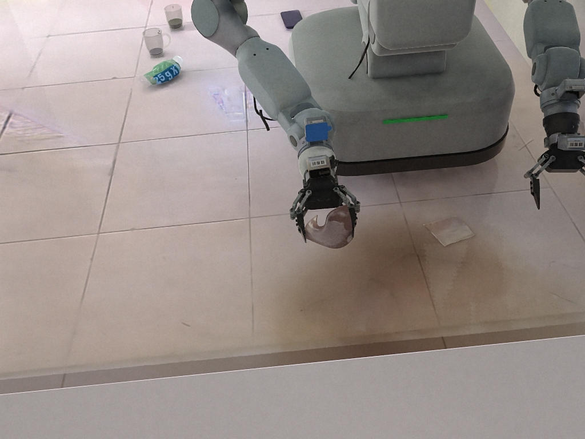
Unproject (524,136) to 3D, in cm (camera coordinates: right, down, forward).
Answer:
(68.3, -24.4, 171.3)

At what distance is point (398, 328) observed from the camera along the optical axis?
4.133ft

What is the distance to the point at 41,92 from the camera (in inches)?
81.89

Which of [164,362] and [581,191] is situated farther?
[581,191]

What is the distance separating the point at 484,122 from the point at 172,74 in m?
1.128

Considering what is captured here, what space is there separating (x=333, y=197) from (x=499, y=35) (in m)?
1.414

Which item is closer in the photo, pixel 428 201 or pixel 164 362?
pixel 164 362

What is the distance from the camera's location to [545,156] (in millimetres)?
1142

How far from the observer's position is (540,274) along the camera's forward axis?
1.342 meters

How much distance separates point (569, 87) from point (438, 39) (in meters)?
0.297

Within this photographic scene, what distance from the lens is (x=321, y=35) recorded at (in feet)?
5.459

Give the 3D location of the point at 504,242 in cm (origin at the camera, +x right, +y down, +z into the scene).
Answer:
(51.5, 5.6, 141.8)

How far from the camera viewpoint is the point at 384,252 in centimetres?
142.1

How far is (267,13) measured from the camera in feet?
7.945

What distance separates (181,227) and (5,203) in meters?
0.540

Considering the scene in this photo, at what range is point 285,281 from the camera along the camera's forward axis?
54.20 inches

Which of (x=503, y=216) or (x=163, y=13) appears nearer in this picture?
(x=503, y=216)

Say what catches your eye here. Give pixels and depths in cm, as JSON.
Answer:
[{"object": "clear container", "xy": [156, 36], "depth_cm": 215.0}, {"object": "green blue bottle", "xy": [158, 76], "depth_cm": 204.8}, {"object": "curled sandpaper", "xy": [325, 237], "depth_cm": 103.3}]
